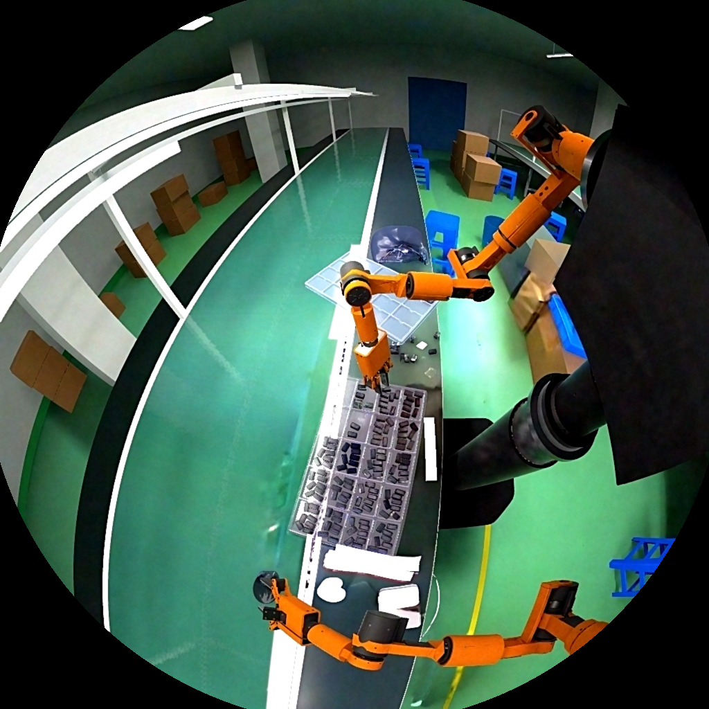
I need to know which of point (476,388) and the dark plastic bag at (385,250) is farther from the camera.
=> point (476,388)
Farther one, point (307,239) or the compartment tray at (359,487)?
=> point (307,239)
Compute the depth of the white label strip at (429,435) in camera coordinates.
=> 686 mm
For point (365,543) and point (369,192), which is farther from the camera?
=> point (369,192)
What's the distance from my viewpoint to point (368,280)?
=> 478 mm
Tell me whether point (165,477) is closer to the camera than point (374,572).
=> no
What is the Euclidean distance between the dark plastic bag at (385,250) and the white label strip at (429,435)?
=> 848 mm
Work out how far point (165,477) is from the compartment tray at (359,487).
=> 670 mm
